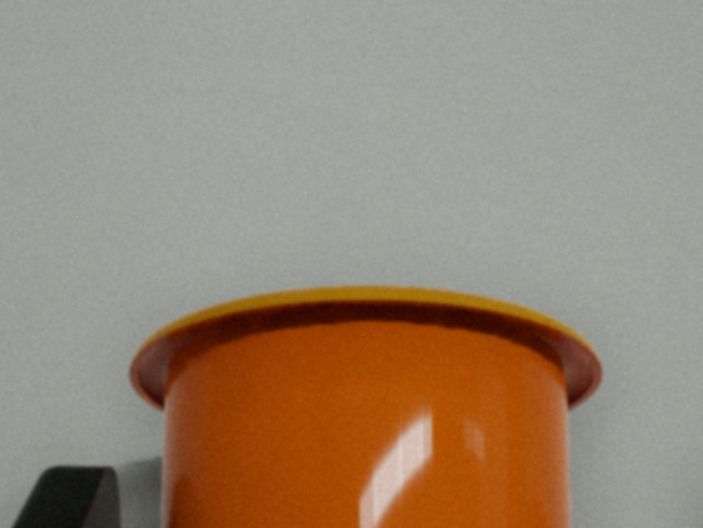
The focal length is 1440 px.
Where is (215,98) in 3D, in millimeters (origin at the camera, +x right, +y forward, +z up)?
(-20, 210, 24)

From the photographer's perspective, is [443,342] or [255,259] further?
[255,259]

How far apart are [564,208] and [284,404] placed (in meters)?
0.08

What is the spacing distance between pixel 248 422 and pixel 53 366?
5.8 cm

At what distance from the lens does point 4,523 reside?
17.6 cm

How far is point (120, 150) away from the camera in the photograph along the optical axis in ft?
0.67

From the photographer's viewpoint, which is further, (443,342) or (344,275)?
(344,275)

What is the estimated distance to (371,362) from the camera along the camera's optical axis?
135mm

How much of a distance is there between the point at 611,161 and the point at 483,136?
19 mm

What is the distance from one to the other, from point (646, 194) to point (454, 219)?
0.03 metres

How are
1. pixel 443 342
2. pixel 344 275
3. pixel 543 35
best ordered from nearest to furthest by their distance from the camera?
pixel 443 342 → pixel 344 275 → pixel 543 35

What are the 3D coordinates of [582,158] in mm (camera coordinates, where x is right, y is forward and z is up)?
(33, 204, 15)

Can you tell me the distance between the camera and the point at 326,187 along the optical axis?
0.20 metres

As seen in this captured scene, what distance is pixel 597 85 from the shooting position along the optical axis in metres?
0.21

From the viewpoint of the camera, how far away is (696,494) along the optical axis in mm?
177

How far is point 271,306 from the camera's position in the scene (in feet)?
0.44

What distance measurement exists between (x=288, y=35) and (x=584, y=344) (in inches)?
3.53

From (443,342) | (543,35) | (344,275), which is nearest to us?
(443,342)

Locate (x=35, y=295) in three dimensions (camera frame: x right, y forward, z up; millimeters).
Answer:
(-42, 193, -4)

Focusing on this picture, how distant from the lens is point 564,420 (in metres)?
0.15

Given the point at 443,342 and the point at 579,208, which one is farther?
the point at 579,208

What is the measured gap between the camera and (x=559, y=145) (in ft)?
0.67

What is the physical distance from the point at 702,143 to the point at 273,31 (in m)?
0.07
